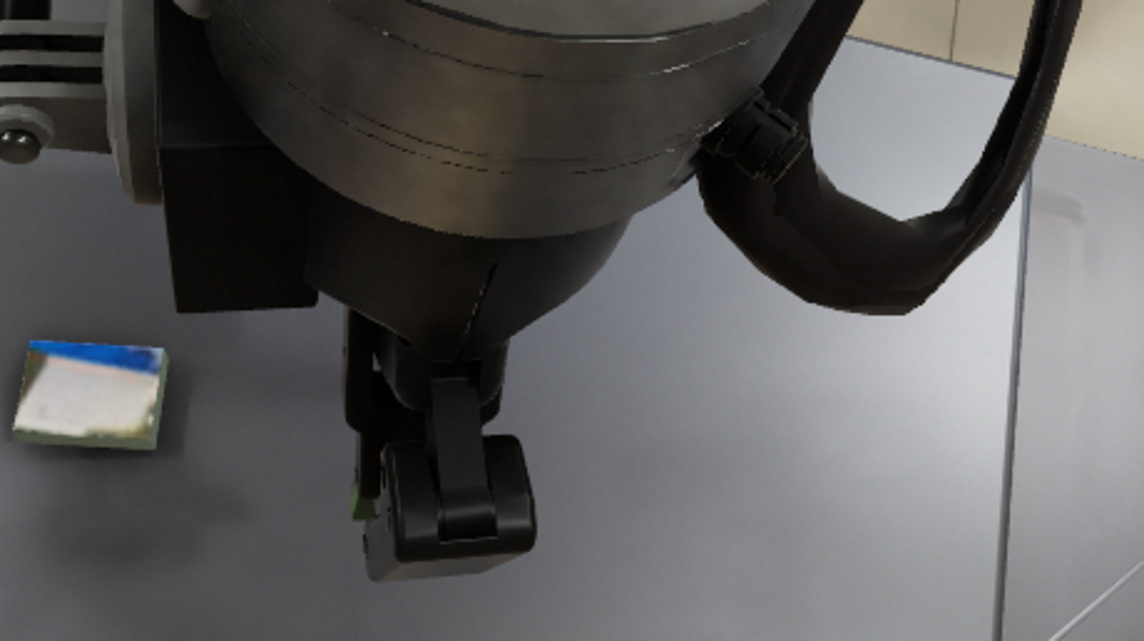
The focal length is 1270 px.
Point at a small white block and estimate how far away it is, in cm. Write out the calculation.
Position in the image: (118, 416)
Edges: (20, 390), (161, 399)
Span in pixels = √((161 - 20)² + (399 - 390)²) = 141 px
Real span ≈ 5.0 cm
Distance from the camera = focal length × real span / span in pixels = 1270 × 5.0 / 141 = 45.0 cm
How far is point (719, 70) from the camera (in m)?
0.153
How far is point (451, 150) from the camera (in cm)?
15.9
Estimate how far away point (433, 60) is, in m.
0.144
